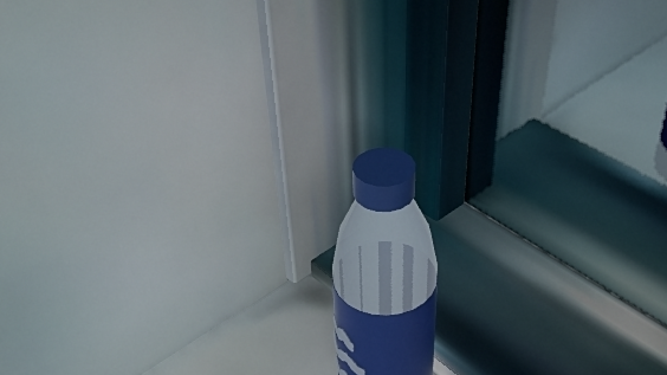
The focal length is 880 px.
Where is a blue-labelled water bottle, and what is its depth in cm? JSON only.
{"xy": [389, 374], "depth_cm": 49.9}
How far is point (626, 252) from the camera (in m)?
0.596
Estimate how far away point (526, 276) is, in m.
0.639
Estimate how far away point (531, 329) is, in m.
0.601
